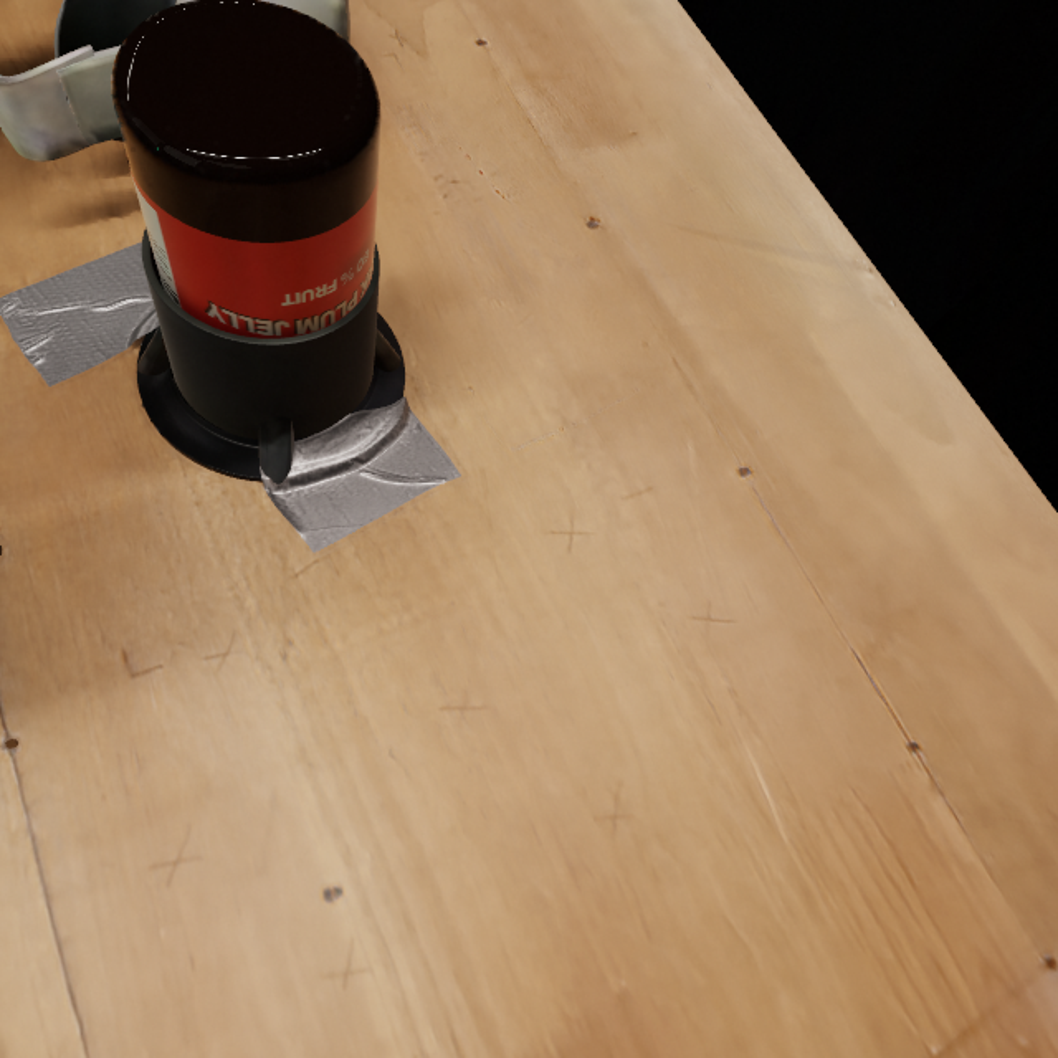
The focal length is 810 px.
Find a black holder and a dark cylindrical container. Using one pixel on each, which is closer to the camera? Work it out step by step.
Black holder: at (311, 376), depth ~ 28.5 cm
Dark cylindrical container: at (237, 149), depth ~ 20.7 cm
Comparison: 20.7 < 28.5
Answer: dark cylindrical container
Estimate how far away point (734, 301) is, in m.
0.413
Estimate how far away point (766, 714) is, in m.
0.320
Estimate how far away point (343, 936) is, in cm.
25.7
